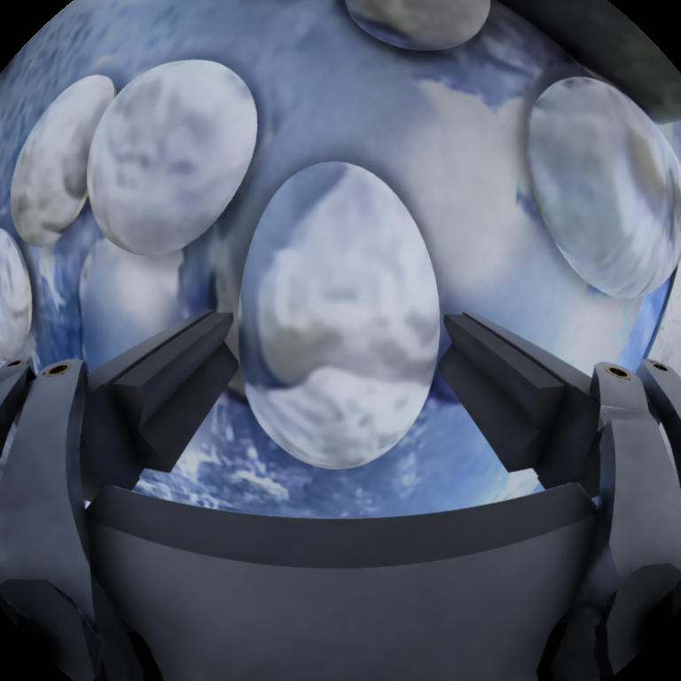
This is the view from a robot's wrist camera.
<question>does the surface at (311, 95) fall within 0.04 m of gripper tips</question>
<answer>Nope</answer>
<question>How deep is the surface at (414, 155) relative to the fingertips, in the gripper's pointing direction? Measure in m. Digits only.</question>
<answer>0.006</answer>
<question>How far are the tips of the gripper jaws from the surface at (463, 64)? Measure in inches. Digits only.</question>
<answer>5.1</answer>
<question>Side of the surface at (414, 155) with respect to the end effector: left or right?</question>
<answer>right</answer>
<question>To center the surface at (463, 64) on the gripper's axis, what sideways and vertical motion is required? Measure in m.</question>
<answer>right by 0.053, then up by 0.118</answer>
